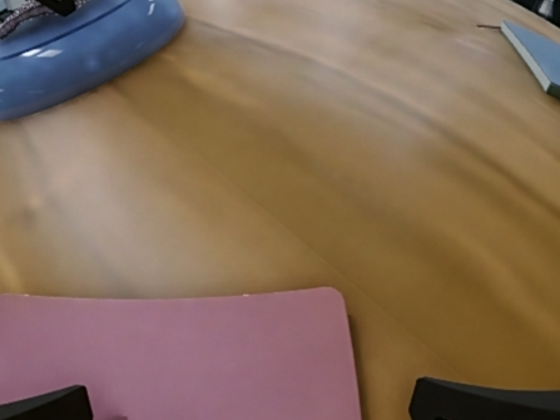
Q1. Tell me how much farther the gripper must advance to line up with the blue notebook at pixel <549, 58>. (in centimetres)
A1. Around 13.3 cm.

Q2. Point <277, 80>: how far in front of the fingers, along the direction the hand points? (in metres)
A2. Around 0.130 m.

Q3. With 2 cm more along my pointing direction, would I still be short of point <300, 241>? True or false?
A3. True.

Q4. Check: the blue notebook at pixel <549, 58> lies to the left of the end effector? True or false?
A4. False.

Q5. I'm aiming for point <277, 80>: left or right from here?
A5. Right.

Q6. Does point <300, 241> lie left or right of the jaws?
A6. Right.

